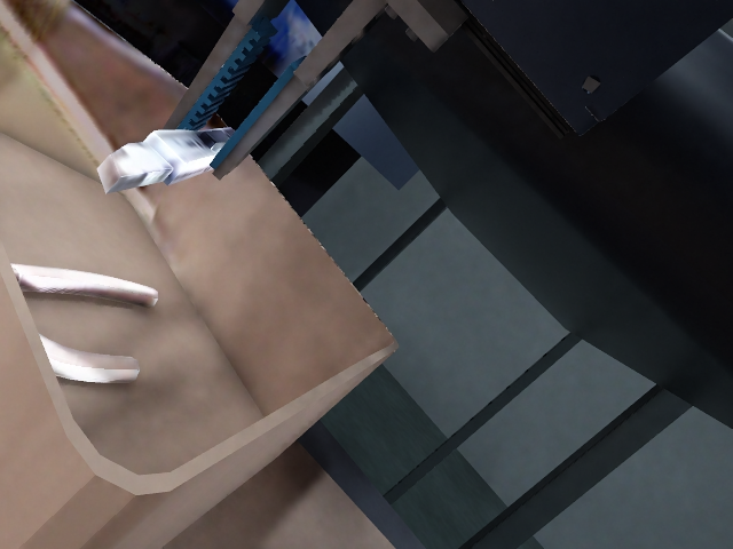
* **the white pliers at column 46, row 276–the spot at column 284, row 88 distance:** 14.9 cm
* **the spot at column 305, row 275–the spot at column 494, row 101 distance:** 15.1 cm
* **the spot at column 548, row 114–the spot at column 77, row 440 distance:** 14.2 cm
